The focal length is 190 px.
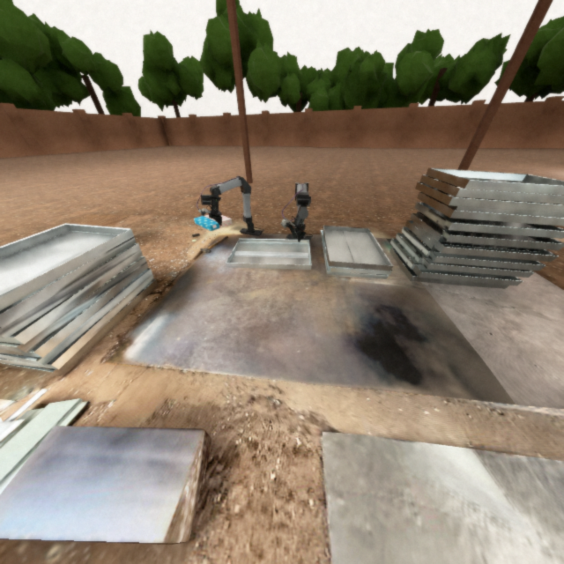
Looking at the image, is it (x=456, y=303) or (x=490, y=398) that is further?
(x=456, y=303)

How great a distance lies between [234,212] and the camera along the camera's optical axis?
7.633ft

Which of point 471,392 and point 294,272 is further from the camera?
point 294,272

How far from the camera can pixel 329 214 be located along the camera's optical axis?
2253mm

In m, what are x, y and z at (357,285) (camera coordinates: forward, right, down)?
(1.175, 0.462, 0.024)

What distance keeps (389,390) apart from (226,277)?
1.035 meters

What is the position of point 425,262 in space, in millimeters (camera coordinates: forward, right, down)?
(1181, 882, -122)

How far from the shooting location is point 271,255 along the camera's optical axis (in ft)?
4.799

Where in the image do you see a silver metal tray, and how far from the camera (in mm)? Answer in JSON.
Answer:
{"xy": [275, 264], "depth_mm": 1305}

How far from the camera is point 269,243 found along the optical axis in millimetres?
1632

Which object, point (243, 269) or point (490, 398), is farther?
point (243, 269)

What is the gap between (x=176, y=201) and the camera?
8.836 feet

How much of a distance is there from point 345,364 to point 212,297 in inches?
30.52

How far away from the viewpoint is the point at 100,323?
2.884 feet

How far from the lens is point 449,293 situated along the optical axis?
3.810ft

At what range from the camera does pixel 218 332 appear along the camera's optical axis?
2.983 ft

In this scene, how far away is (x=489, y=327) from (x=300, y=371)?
3.259ft

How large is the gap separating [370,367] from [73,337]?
1211 mm
